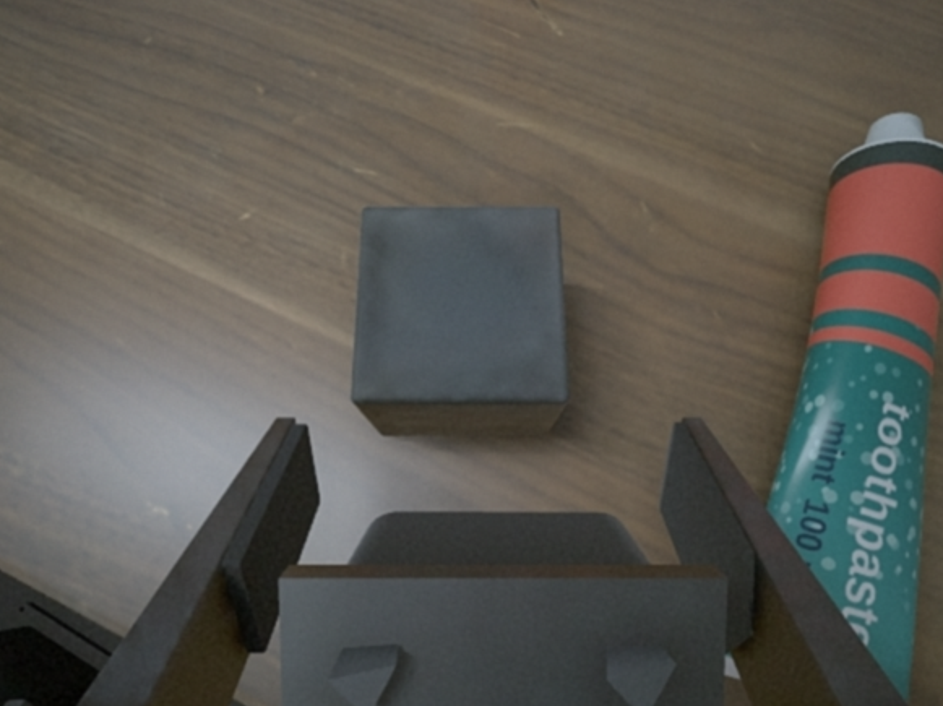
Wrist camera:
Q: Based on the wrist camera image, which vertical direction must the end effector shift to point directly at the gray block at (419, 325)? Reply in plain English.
Move the hand up.
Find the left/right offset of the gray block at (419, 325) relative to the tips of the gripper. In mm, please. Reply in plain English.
Close to 18 mm to the left.
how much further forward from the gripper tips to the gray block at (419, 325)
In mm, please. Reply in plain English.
Looks like 29 mm.
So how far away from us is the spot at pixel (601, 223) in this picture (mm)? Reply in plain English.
Looks like 214 mm.
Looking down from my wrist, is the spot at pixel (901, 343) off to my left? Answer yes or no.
No.
